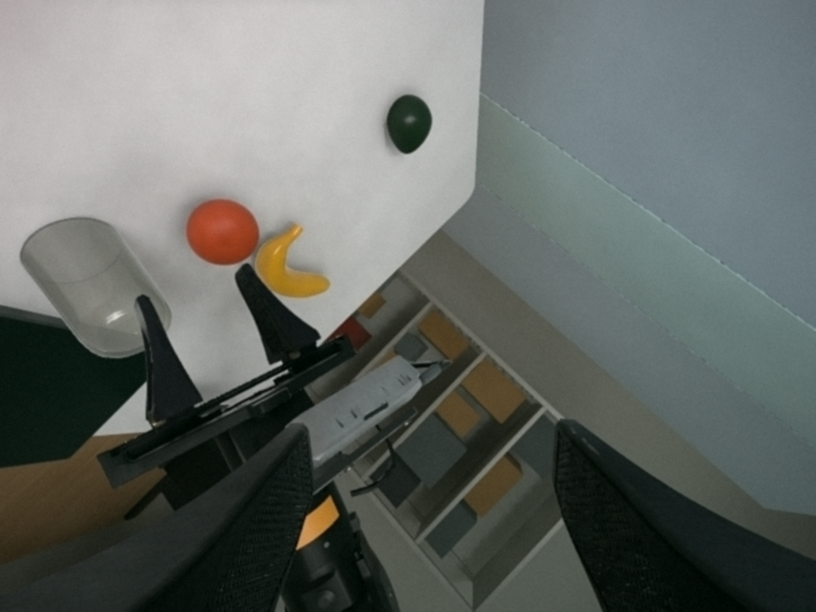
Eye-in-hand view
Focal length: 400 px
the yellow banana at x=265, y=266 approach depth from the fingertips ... 37cm.
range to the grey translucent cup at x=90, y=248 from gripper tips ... 31cm.
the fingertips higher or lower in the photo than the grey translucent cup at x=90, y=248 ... Lower.
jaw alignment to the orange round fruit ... 19cm left and 3cm up.
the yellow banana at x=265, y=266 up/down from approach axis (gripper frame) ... 2cm down.
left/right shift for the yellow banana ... 19cm left.
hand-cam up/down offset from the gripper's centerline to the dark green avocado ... 15cm up.
